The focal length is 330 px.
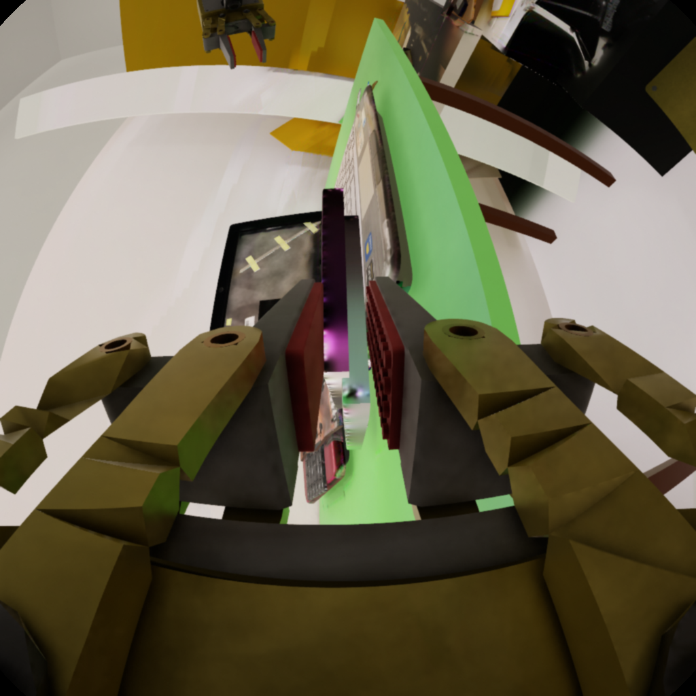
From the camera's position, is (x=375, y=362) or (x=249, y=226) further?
(x=249, y=226)

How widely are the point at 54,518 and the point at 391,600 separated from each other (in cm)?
2.2

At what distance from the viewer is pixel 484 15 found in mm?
412

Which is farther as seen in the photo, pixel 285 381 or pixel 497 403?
pixel 285 381

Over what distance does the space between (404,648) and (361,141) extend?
0.369 metres

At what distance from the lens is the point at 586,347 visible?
0.120 ft

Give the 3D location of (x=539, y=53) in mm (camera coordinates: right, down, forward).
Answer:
(372, -573, 370)

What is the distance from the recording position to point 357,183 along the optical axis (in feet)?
1.002

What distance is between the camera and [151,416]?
0.025m

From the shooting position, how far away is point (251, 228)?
48.2 centimetres

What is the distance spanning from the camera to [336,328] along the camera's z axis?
0.096 meters

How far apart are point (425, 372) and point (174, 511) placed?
0.108 feet

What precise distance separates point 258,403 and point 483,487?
0.038 m

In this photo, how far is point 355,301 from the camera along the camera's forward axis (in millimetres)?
110

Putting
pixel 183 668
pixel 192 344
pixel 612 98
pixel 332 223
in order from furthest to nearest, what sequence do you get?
pixel 612 98, pixel 332 223, pixel 192 344, pixel 183 668

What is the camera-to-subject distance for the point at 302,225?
478mm

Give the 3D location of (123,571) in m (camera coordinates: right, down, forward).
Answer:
(-0.013, 0.013, 0.012)

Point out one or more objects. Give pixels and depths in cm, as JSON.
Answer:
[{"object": "broken laptop keyboard", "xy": [313, 470], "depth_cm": 42.1}]
